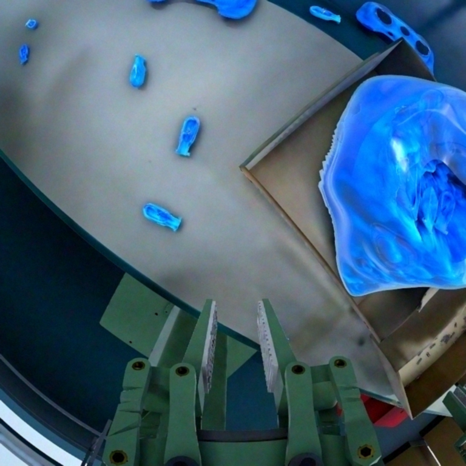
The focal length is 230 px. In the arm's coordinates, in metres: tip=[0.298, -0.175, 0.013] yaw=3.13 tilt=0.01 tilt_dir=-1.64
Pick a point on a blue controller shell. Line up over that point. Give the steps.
Blue controller shell: at (366, 16)
Going straight down, the gripper lands at: (235, 267)
Offset right in the image ≈ 0.192 m
Offset up in the image ≈ 0.364 m
Image right, in the arm's axes = (cos(yaw), sin(yaw)) = (cos(3.13), sin(3.13)) = (-1.000, 0.012)
Image up, in the arm's axes = (-sin(yaw), cos(yaw)) = (-0.012, -1.000)
Move = offset right × image right + offset up × image up = 0.192 × (-1.000, 0.012) + 0.364 × (-0.012, -1.000) = (-0.196, -0.362) m
New position = tip + move = (0.298, -0.175) + (-0.196, -0.362) = (0.102, -0.537) m
Distance to move = √((-0.196)² + (-0.362)²) = 0.412 m
Lined up before the move (within 0.02 m)? 0.412 ≥ 0.02, so no
